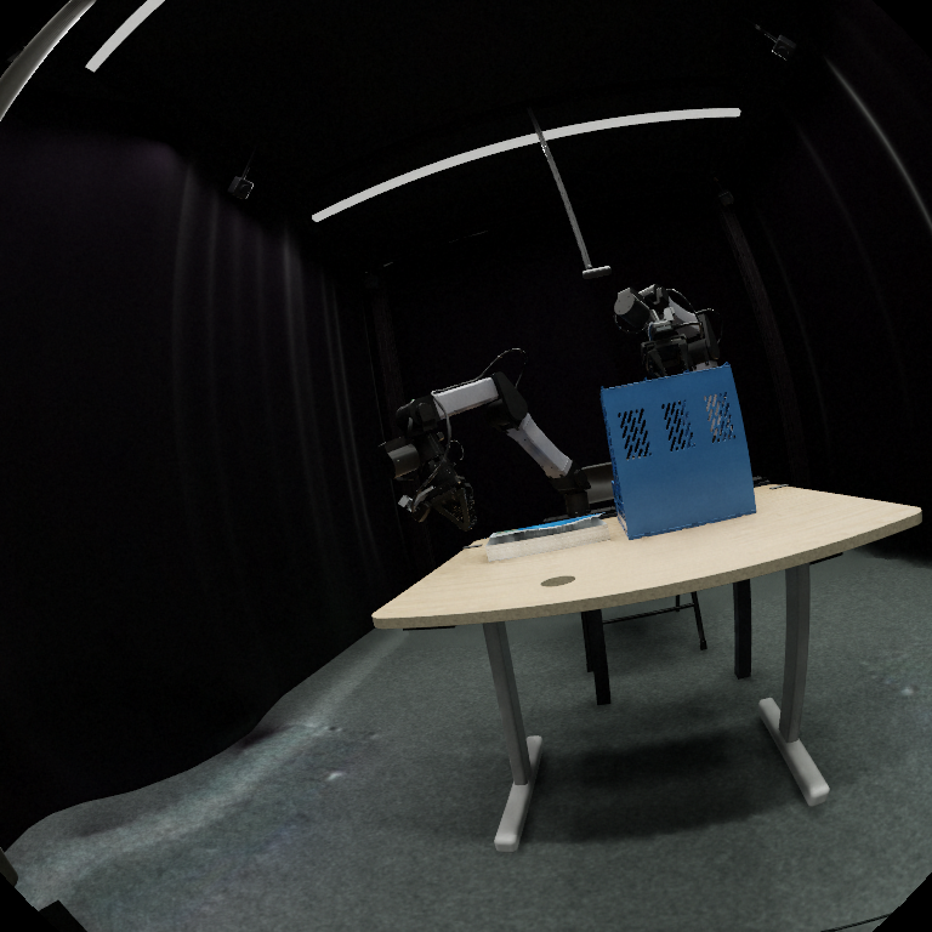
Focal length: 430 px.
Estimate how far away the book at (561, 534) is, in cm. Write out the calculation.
Real size ~ 23.4 cm
Opposite edges: (485, 549), (607, 526)
Size in pixels = sqrt((607 - 485)**2 + (549 - 526)**2) = 124 px
Distance = focal length * real size / size in pixels = 430 * 23.4 / 124 = 81.1 cm
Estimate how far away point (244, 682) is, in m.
1.017
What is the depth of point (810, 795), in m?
0.431
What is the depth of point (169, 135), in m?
0.888
